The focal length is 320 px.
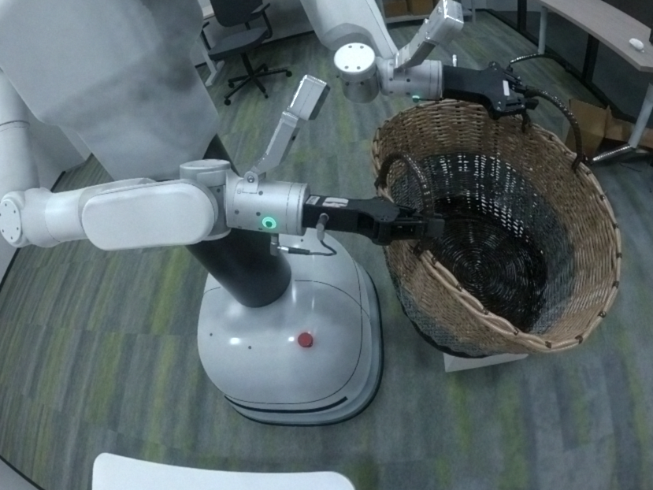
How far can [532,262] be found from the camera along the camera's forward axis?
1.935ft

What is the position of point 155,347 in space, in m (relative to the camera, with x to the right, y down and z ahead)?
(-0.771, 0.481, 1.294)

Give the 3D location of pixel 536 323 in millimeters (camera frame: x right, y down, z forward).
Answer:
(365, 141, 475)

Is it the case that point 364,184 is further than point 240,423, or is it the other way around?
point 364,184

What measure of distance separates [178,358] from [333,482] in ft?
3.419

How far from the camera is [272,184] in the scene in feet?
1.102

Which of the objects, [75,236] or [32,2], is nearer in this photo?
[32,2]

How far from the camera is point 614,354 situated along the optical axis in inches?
32.98

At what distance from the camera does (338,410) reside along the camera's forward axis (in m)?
0.911

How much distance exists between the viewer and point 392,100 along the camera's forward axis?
198.6cm

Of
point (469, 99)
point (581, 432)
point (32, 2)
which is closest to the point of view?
point (32, 2)

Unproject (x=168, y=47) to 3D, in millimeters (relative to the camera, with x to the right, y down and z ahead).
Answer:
(-175, -219, 284)

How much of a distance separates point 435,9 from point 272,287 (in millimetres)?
630

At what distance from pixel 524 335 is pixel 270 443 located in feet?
3.308

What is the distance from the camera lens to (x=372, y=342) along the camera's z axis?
1.017m

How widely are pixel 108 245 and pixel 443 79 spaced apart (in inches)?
18.87

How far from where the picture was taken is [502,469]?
0.765 meters

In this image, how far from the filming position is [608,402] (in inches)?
29.79

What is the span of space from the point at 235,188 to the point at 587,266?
46.8 centimetres

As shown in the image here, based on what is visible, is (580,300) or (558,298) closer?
(580,300)

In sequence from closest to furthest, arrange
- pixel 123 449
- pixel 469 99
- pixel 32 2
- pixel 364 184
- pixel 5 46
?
1. pixel 32 2
2. pixel 5 46
3. pixel 469 99
4. pixel 123 449
5. pixel 364 184

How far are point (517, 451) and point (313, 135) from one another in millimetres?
1903

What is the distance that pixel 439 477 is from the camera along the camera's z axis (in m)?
0.811
